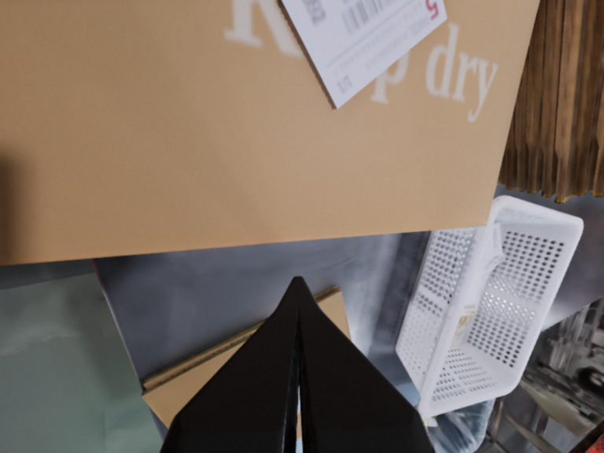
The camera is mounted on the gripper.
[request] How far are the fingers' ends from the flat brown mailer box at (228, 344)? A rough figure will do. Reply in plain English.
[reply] 29 cm, roughly.
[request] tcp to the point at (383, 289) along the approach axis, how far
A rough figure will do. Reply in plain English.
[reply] 26 cm.
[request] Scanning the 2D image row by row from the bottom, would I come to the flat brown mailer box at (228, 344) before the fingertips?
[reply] Yes.
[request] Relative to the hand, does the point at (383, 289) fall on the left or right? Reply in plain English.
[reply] Easy: right.
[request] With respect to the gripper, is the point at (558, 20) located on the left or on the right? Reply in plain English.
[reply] Should be right.
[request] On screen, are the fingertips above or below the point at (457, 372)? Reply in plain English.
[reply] In the picture, the fingertips are above the point at (457, 372).
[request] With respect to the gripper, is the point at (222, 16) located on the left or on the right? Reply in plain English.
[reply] Left.
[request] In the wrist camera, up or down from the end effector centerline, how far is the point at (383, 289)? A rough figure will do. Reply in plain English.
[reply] Around 25 cm down, I think.
